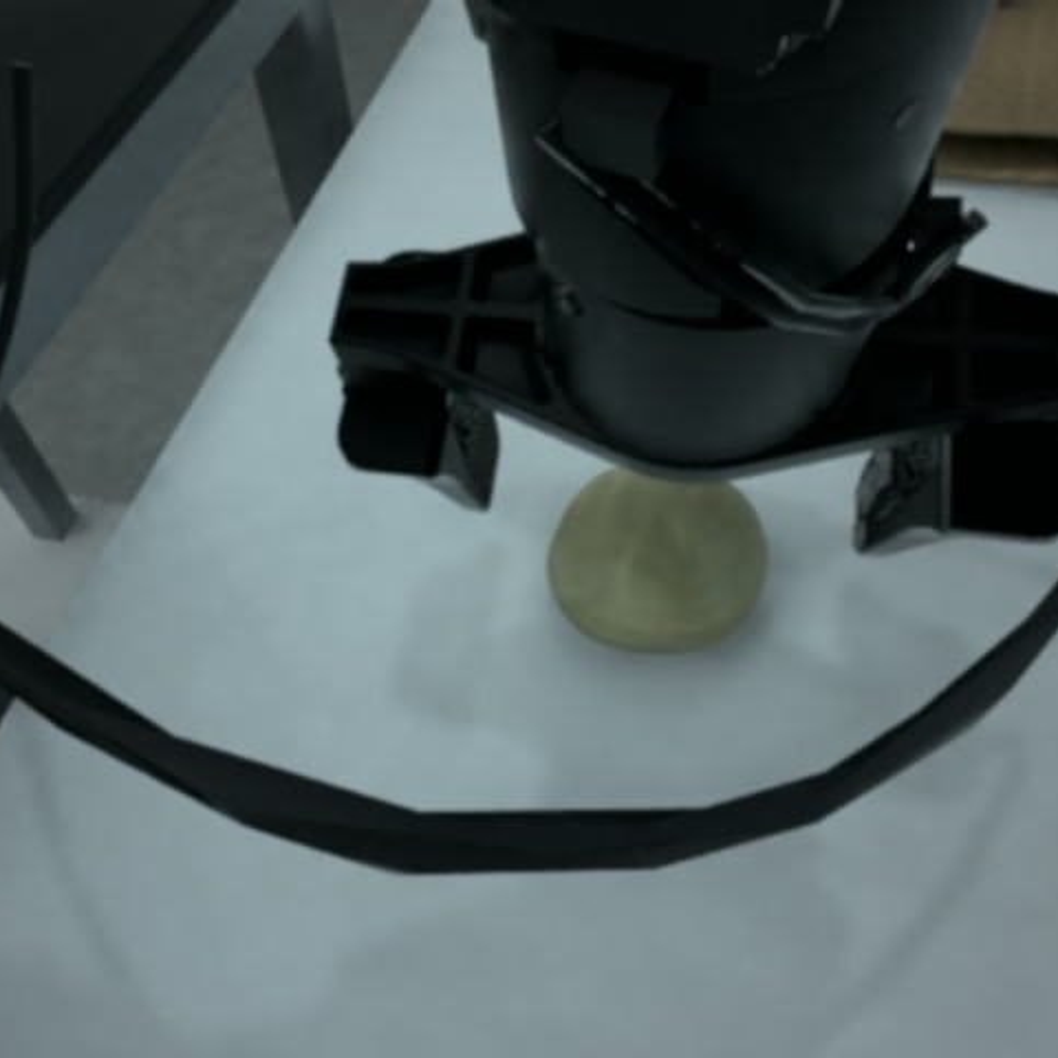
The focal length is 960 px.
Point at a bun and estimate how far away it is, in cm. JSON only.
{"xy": [629, 589], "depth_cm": 26.0}
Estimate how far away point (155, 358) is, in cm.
165.2
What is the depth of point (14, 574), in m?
1.043
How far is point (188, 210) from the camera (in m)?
1.938
